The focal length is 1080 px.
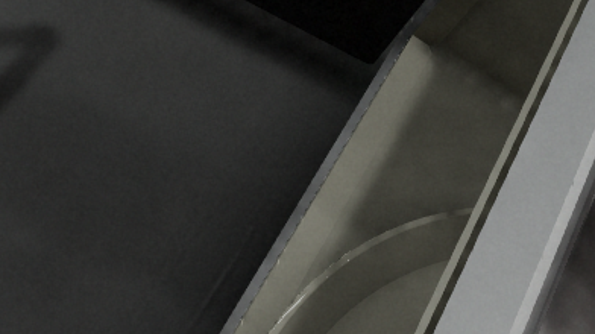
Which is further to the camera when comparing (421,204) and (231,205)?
(231,205)

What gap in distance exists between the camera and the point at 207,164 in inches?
19.33

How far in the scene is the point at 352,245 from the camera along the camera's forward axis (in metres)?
0.42

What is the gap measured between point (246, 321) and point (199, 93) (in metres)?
0.15

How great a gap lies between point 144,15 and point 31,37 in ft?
0.19

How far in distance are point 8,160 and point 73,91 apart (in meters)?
0.05

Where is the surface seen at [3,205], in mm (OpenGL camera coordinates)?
(-123, -16, -445)

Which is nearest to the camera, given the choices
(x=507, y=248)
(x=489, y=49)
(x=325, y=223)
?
(x=507, y=248)

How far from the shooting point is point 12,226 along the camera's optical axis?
1.451ft

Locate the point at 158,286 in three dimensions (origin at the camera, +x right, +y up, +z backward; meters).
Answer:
(-0.059, -0.050, -0.455)

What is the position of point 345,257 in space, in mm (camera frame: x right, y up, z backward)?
(17, -33, -396)

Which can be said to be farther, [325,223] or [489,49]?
[489,49]

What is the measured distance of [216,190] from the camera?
0.49m

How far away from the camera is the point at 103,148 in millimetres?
475

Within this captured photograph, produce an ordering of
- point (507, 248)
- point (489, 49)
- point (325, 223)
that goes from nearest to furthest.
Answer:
point (507, 248) → point (325, 223) → point (489, 49)

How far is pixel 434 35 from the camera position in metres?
0.48

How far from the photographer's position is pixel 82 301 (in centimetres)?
43.9

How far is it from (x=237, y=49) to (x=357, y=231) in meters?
0.14

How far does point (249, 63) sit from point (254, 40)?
0.046 ft

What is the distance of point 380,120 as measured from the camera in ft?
1.49

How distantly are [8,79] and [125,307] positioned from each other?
11.6cm

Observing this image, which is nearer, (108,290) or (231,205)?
(108,290)

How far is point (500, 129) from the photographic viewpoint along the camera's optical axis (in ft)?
1.57
